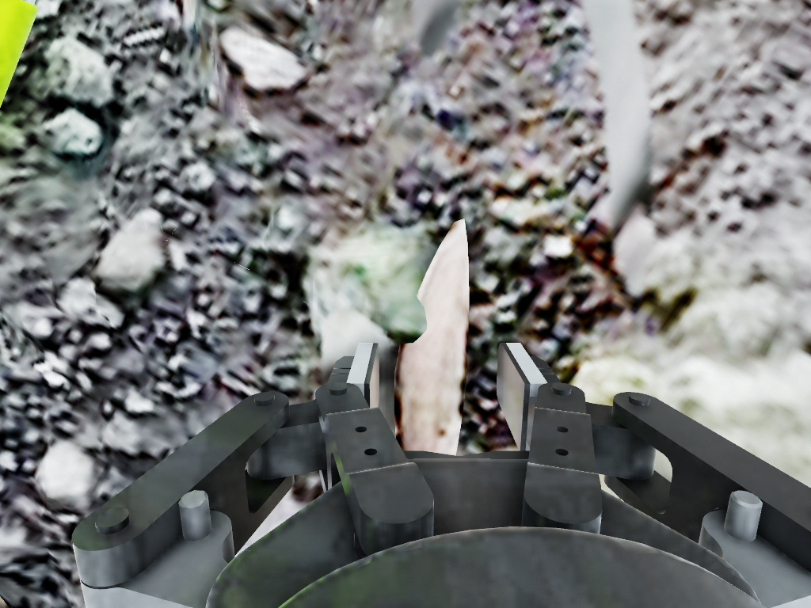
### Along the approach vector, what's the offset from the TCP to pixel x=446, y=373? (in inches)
0.2 inches.

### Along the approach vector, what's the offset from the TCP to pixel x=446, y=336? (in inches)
0.2 inches.

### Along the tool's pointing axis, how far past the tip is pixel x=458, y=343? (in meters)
0.007 meters.

